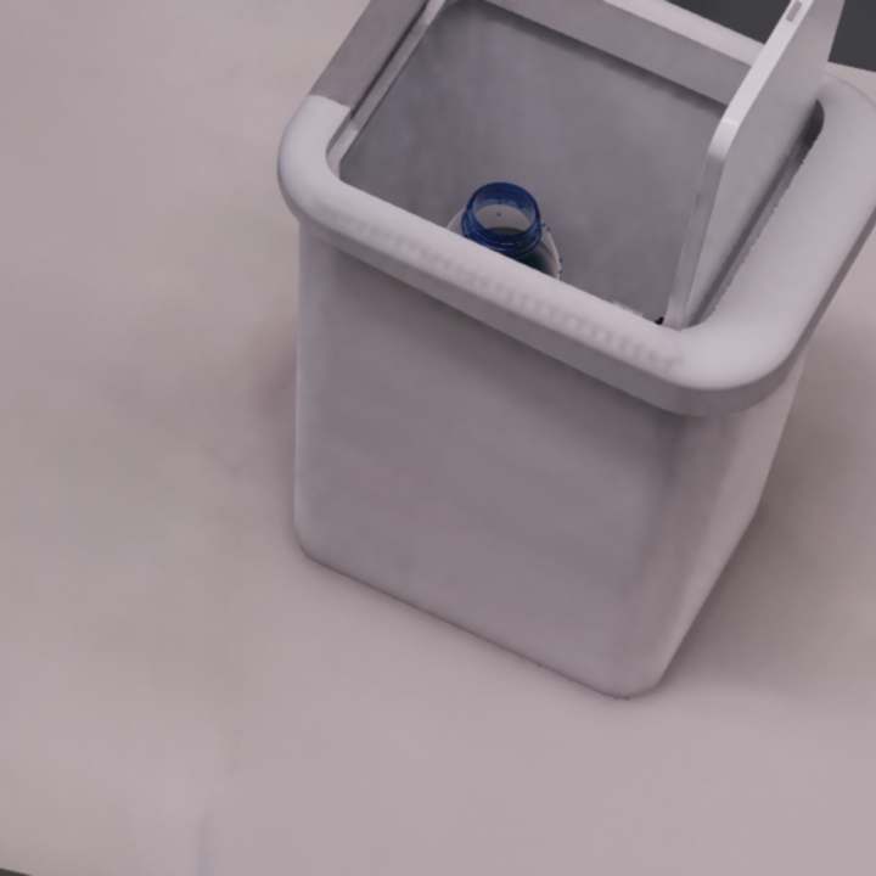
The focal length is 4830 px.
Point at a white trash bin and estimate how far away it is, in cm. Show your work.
Pixel: (469, 364)
Opposite edges: (277, 158), (799, 379)
Size in the image = √((799 − 277)² + (379 − 158)²) = 567 px
Real size ≈ 26.4 cm
Depth = focal length × real size ÷ size in the image = 4830 × 26.4 ÷ 567 = 224.9 cm
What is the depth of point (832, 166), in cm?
228.7
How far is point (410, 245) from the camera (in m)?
2.236
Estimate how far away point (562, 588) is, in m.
2.439
